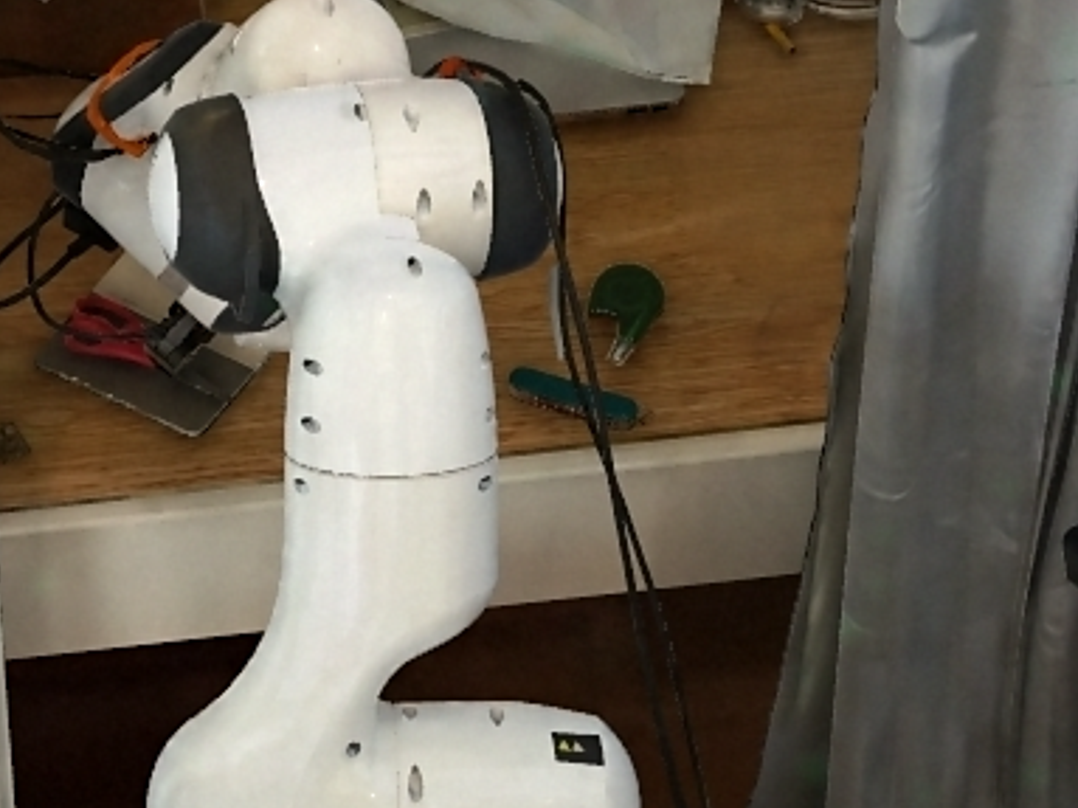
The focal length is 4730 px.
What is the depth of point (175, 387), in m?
3.16
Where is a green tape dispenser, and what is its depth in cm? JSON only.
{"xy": [623, 291], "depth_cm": 321.2}
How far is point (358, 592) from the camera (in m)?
2.40
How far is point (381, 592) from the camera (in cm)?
240.0
